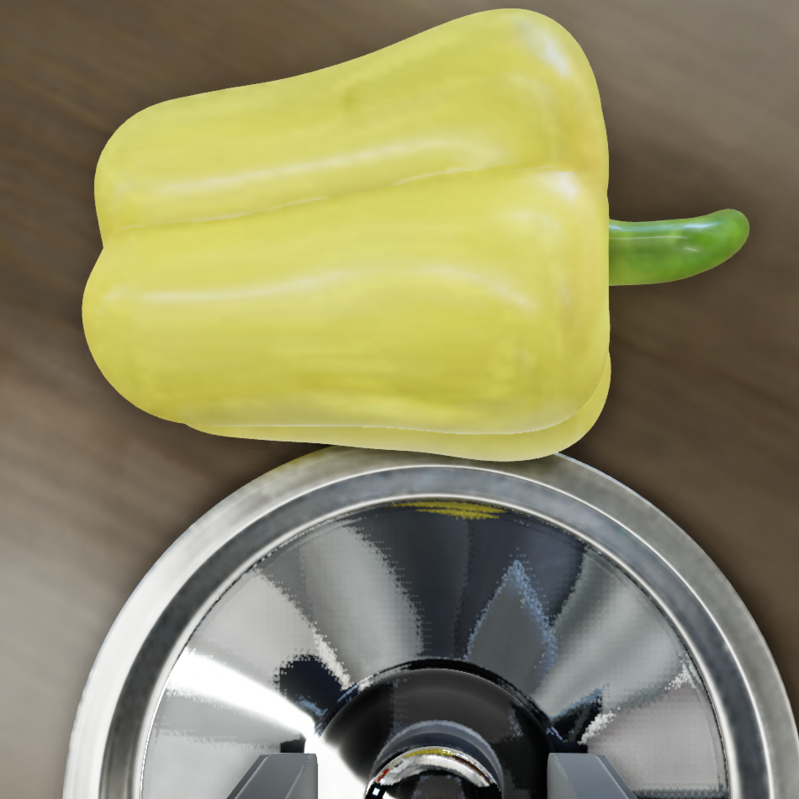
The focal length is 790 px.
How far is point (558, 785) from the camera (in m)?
0.09
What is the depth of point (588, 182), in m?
0.07
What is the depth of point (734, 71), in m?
0.12
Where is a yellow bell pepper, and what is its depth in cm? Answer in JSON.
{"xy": [416, 223], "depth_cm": 7.1}
